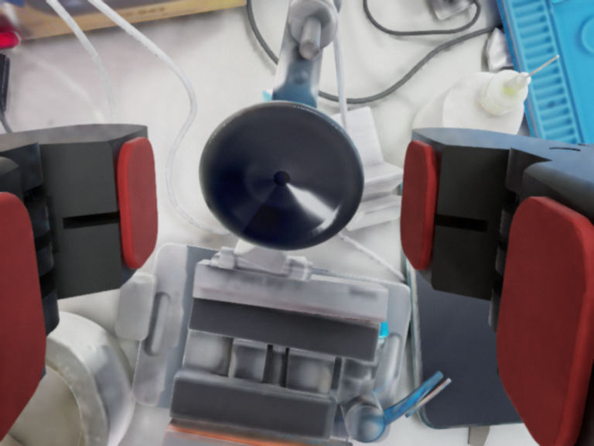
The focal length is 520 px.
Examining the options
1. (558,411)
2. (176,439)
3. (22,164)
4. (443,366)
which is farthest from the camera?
(443,366)

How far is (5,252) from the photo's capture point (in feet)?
0.251

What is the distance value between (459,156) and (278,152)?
72 mm

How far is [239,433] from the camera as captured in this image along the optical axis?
0.274 meters

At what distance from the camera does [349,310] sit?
0.872 feet

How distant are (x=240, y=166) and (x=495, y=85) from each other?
0.425ft

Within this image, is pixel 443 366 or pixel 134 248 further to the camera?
pixel 443 366

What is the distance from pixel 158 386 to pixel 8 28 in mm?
226

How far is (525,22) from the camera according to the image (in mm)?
319

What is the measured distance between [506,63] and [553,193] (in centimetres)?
28.5

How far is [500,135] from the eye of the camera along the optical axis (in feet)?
0.487

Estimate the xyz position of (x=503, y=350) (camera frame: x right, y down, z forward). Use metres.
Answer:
(0.036, 0.022, 0.090)

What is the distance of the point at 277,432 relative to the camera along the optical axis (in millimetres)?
274

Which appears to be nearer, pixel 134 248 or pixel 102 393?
pixel 134 248

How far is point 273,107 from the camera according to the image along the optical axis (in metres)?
0.168

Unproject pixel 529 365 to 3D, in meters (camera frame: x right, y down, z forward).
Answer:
(0.035, 0.022, 0.079)

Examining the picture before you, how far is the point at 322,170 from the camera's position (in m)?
0.182
